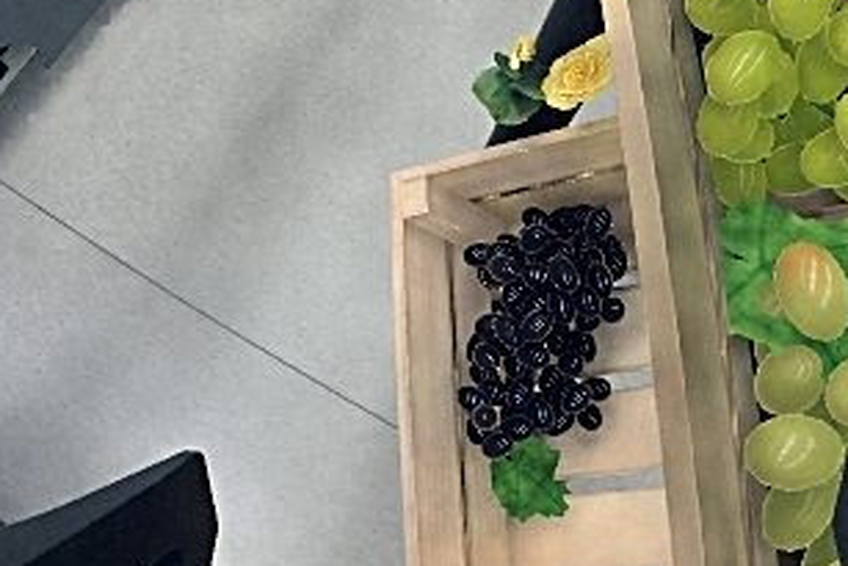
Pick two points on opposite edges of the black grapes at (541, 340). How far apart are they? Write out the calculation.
Actual span: about 22.3 cm
Endpoints: (531, 516), (549, 215)
Apparent span = sqrt((549 - 531)^2 + (516 - 215)^2) = 302 px
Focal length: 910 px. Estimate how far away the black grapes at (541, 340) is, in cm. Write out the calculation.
Distance = focal length * actual span / apparent span = 910 * 22.3 / 302 = 67.2 cm
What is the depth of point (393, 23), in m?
1.208
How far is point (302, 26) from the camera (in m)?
1.174
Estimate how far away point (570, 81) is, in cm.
48.4
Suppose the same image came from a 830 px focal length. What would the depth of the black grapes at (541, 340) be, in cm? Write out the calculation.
Distance = focal length * actual span / apparent span = 830 * 22.3 / 302 = 61.3 cm
